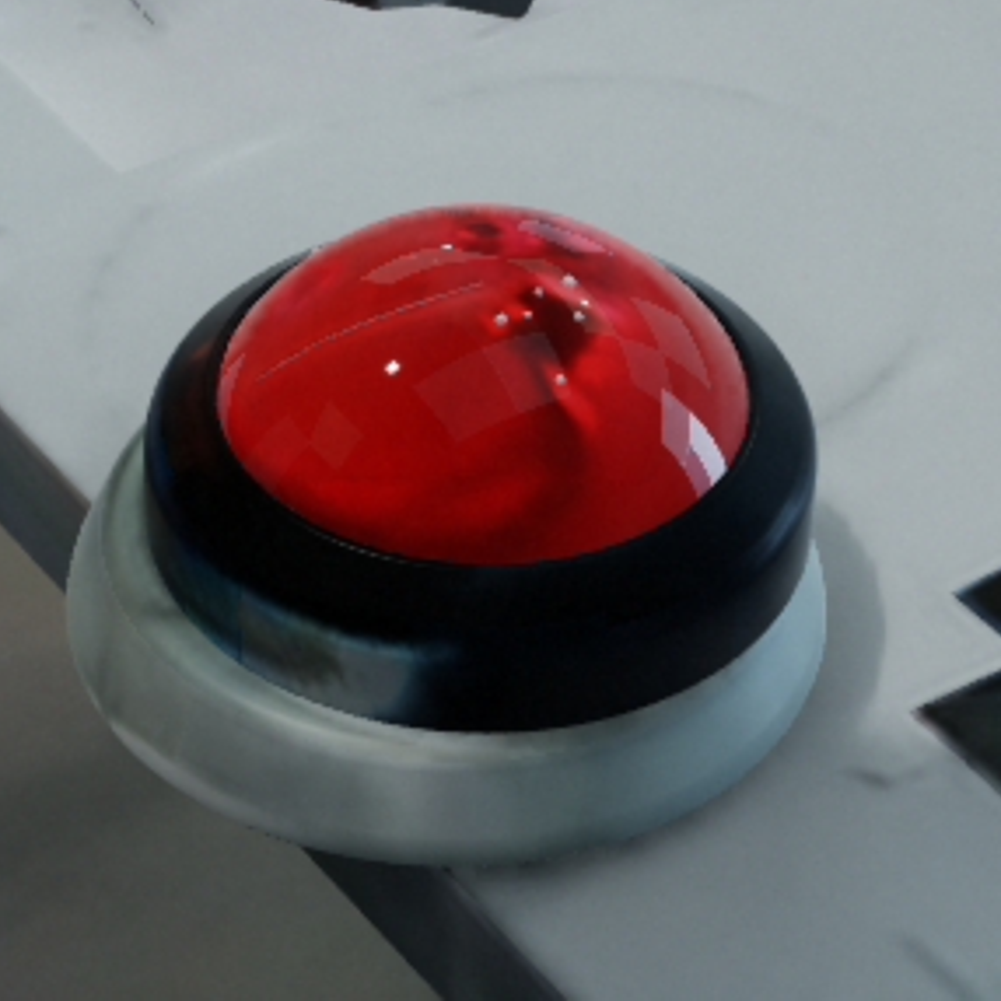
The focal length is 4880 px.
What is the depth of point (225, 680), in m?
0.72
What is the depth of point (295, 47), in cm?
88.2
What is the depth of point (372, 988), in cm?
171.2
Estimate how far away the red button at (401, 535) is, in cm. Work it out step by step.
True size ≈ 11.2 cm
Opposite edges: (81, 535), (811, 535)
Size in the image = 811 - 81 = 730 px
Distance from the camera = focal length × true size / size in the image = 4880 × 11.2 / 730 = 74.9 cm
